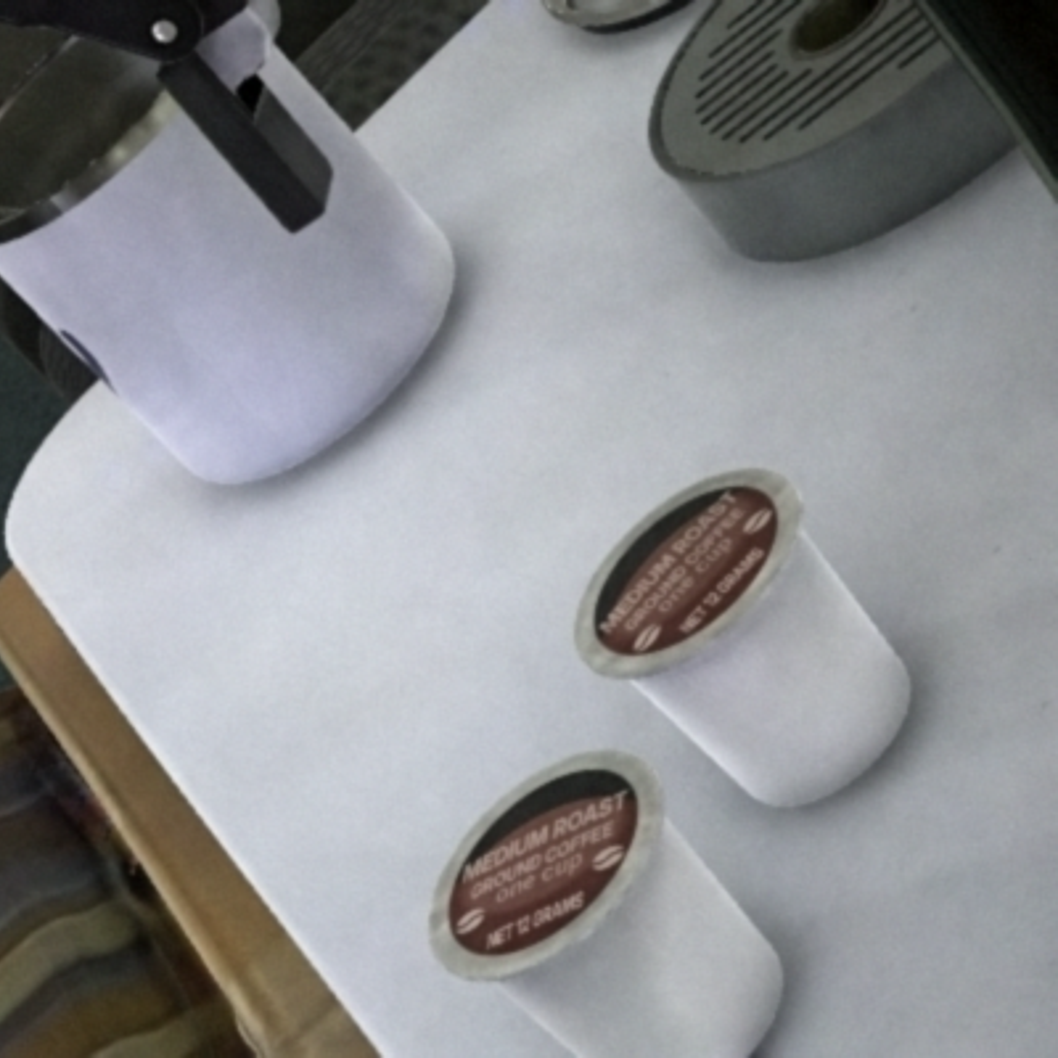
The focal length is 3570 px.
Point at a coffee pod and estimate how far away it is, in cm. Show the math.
Position in the image: (559, 850)
Edge pixels: (511, 999), (708, 870)
Apparent size = √((708 - 511)² + (999 - 870)²) = 235 px
Real size ≈ 4.0 cm
Depth = focal length · real size / apparent size = 3570 · 4.0 / 235 = 60.8 cm
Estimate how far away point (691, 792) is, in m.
0.678
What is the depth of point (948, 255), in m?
0.750
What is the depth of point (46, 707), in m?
0.979
